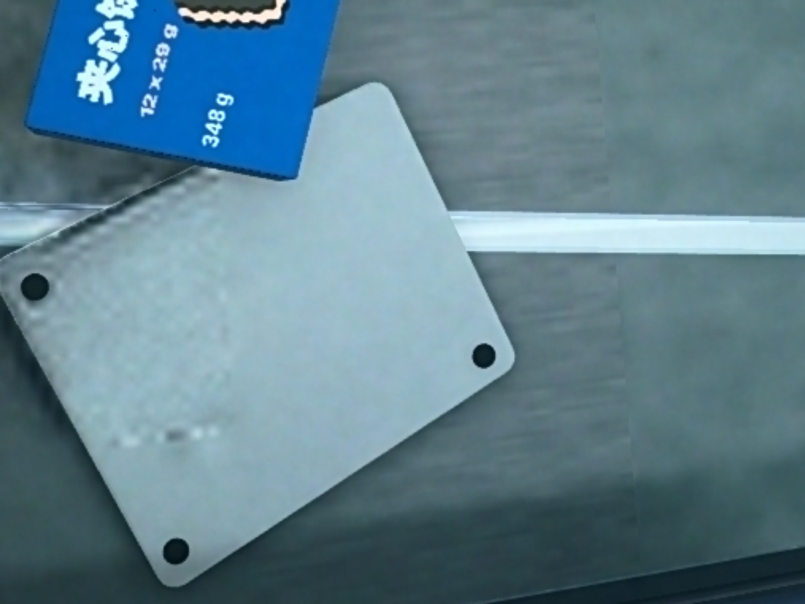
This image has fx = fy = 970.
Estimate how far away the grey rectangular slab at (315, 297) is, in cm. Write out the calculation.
Real span ~ 24.6 cm
Edges: (76, 430), (452, 222)
Span in the image = sqrt((452 - 76)**2 + (430 - 222)**2) = 430 px
Depth = focal length * real span / span in the image = 970 * 24.6 / 430 = 55.5 cm
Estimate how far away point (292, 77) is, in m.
0.51
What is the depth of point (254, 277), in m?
0.56
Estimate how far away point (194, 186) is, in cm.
55.0
